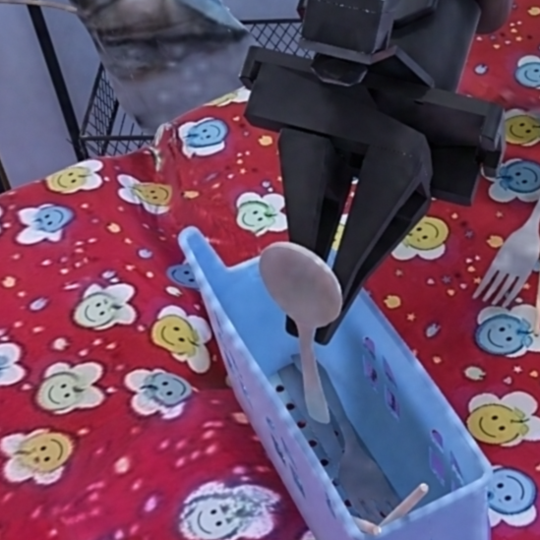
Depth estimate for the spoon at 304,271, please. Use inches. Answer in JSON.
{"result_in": 17.1}
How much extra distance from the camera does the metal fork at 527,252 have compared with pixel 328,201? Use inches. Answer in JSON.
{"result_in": 8.1}
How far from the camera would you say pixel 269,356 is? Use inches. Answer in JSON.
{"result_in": 26.9}
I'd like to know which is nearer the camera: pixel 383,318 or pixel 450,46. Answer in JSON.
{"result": "pixel 450,46"}
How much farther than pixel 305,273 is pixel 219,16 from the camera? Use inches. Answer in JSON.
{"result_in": 26.0}
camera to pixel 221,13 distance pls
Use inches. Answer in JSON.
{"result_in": 43.2}
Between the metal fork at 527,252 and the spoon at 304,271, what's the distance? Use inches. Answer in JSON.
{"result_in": 11.9}
